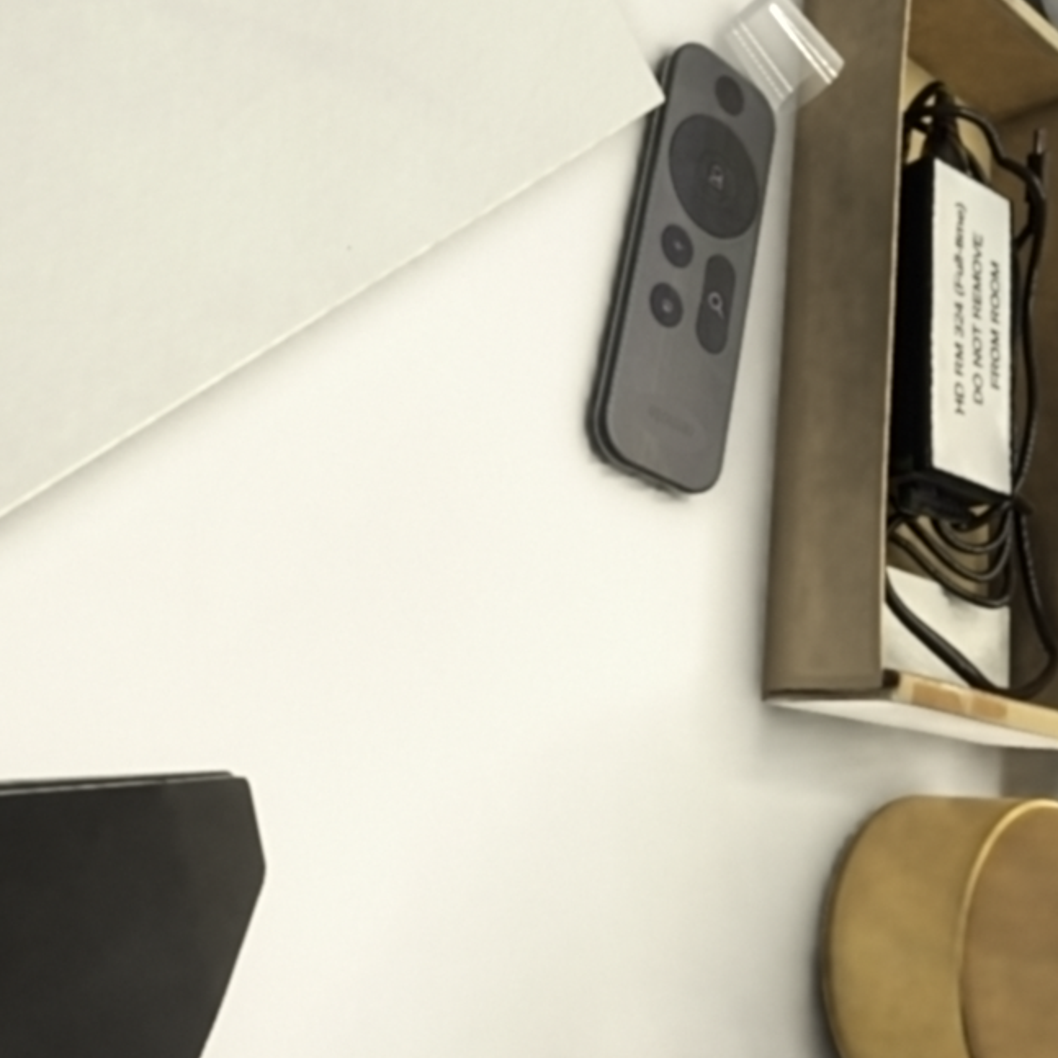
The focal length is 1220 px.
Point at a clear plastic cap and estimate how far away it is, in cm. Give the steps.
Pixel: (759, 30)
Opposite edges: (743, 8), (815, 95)
Apparent size = sqrt((815 - 743)^2 + (95 - 8)^2) = 113 px
Physical size: about 3.7 cm
Distance from the camera = focal length * physical size / apparent size = 1220 * 3.7 / 113 = 39.9 cm
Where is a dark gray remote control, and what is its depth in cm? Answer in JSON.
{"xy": [710, 161], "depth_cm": 37.2}
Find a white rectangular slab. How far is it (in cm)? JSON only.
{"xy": [174, 134], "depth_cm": 25.4}
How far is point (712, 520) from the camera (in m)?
0.359
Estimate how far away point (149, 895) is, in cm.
8.2
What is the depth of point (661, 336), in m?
0.346
